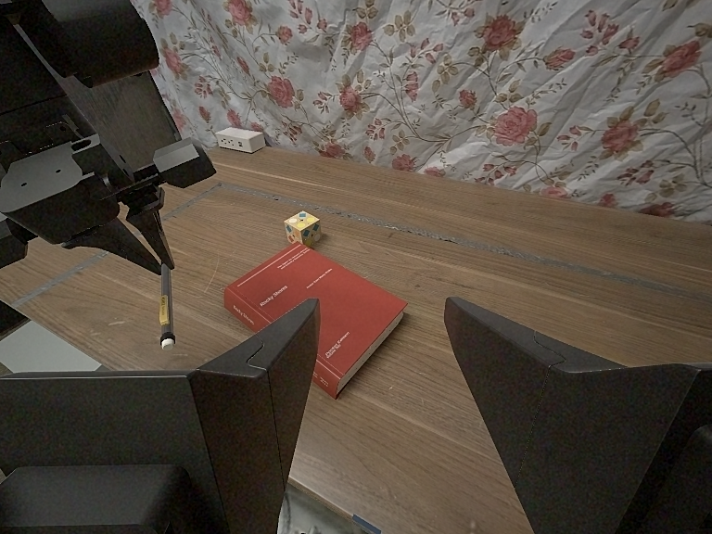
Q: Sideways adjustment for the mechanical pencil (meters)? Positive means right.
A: -0.164
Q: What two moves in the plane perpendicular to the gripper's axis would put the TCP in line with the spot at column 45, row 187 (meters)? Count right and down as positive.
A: [-0.198, -0.036]
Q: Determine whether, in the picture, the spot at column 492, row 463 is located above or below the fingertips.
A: Below.
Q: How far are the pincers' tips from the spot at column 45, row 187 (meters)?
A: 0.220
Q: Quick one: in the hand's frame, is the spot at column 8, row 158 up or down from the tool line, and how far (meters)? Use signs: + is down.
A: -0.052
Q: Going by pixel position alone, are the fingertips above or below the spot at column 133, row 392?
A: Above.
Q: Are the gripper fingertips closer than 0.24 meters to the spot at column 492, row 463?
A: No.
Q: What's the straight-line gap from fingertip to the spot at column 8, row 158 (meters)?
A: 0.271
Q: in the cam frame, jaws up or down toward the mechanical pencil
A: down
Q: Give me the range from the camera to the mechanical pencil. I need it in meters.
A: 0.240
